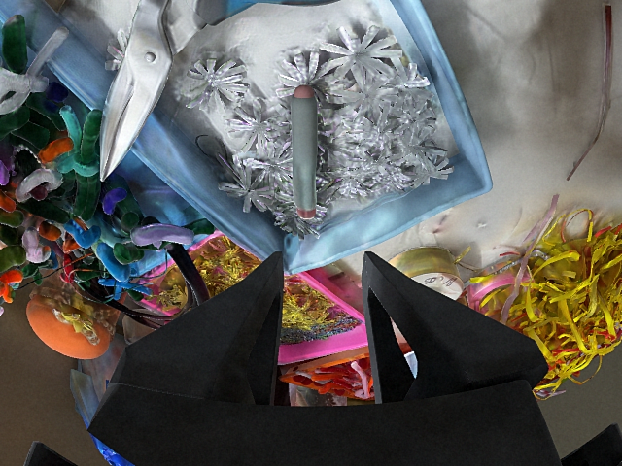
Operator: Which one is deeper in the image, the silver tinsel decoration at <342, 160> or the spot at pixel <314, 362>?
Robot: My answer is the spot at pixel <314, 362>.
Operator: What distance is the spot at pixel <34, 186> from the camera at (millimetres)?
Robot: That's 107 mm.
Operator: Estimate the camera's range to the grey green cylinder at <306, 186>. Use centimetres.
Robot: I'd say 14.6 cm.
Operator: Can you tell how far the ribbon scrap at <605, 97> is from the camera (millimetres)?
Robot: 114 mm.
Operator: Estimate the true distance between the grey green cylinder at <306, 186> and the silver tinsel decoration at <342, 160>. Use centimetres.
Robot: About 2.4 cm, straight-line.
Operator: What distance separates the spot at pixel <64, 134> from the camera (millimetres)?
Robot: 117 mm from the camera.
